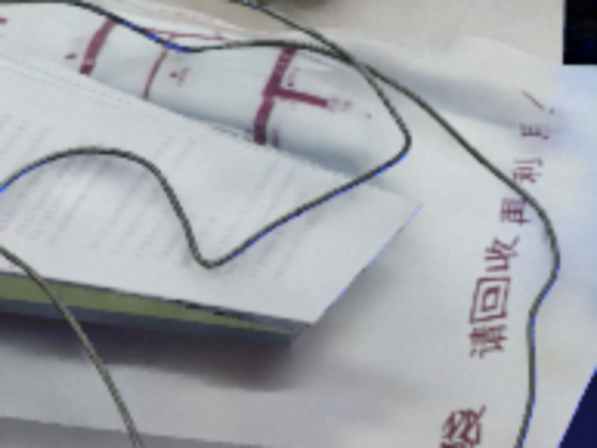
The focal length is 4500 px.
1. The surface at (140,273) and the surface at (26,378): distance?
0.07 metres
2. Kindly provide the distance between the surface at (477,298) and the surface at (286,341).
0.10 metres
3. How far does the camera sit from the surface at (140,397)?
1.87 metres
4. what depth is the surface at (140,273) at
1.86 metres
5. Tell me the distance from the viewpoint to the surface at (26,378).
1.88 metres
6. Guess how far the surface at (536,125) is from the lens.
2.11 metres
